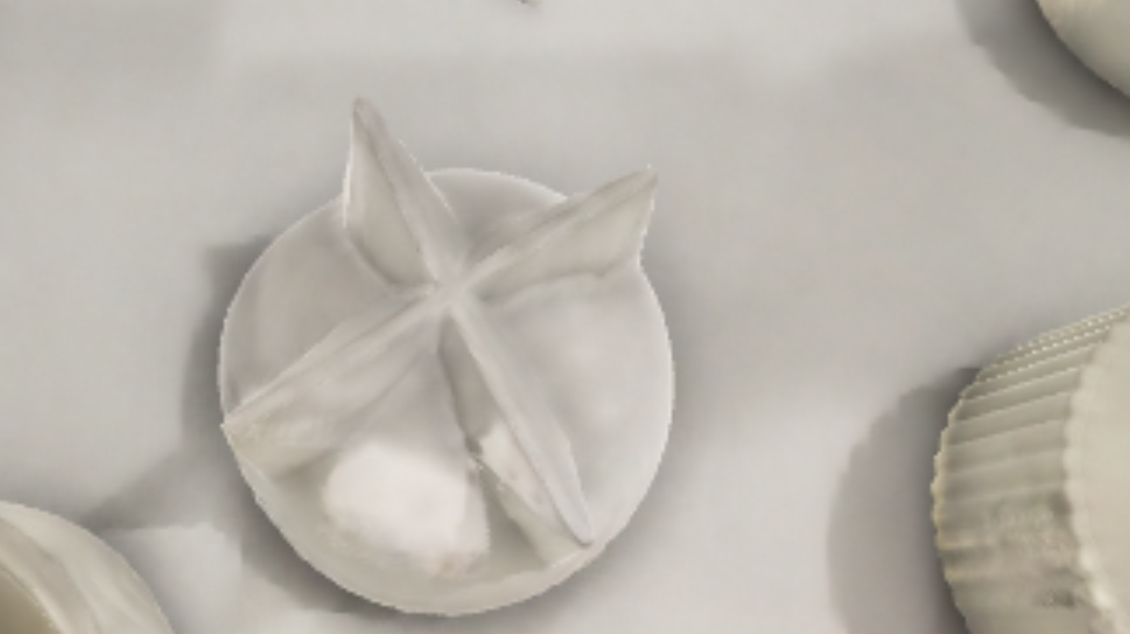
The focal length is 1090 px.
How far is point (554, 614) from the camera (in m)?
0.201
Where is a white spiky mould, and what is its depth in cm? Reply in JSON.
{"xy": [446, 306], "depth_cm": 16.4}
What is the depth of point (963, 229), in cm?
23.0
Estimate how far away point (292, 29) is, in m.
0.241
